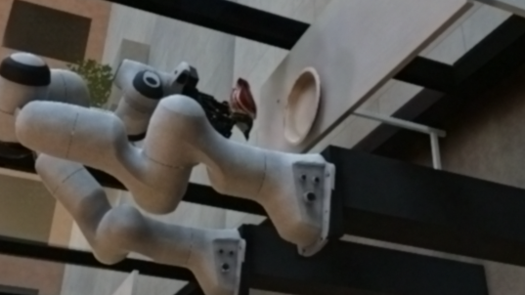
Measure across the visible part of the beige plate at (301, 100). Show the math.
Real span ≈ 21.8 cm
Opposite edges: (293, 145), (312, 67)
Span in pixels = √((312 − 293)² + (145 − 67)²) = 80 px
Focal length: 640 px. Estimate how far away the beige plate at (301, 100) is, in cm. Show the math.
Distance from the camera = focal length × real span ÷ span in pixels = 640 × 21.8 ÷ 80 = 174.4 cm
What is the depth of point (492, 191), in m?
1.503
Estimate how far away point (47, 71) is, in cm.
127.9
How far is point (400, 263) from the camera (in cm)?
192.4
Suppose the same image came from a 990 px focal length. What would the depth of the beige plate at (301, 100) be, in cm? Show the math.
Distance from the camera = focal length × real span ÷ span in pixels = 990 × 21.8 ÷ 80 = 269.8 cm
